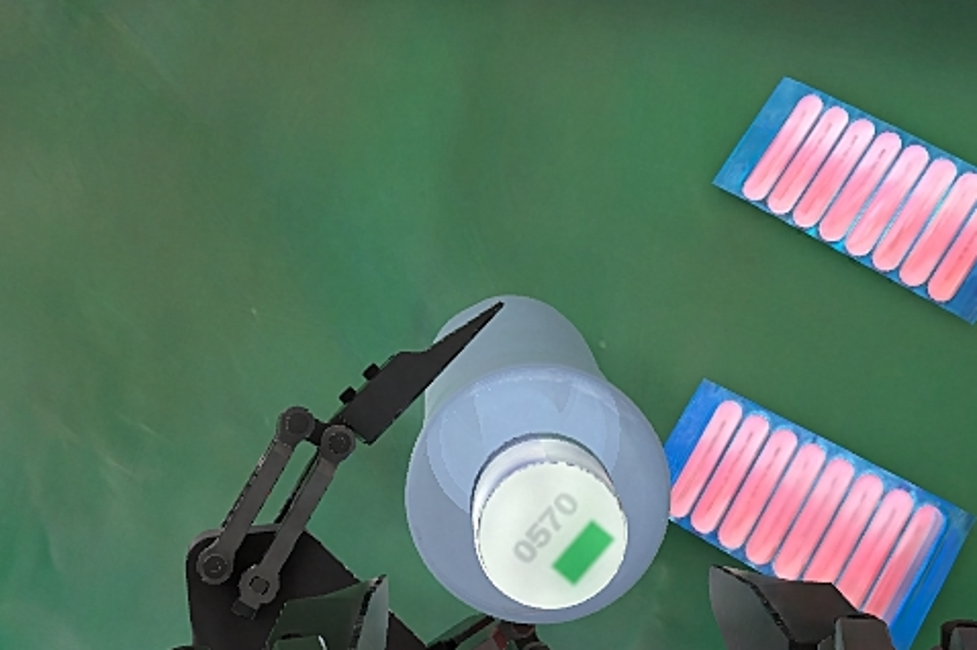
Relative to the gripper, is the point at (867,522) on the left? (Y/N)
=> N
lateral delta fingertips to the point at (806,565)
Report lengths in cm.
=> 11.1 cm right
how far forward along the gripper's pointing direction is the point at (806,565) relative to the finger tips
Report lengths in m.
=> 0.240 m
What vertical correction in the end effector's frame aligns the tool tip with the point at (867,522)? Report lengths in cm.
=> 4.9 cm down
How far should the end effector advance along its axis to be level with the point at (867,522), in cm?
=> 23.9 cm
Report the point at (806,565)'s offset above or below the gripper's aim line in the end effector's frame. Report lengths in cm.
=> 6.6 cm down
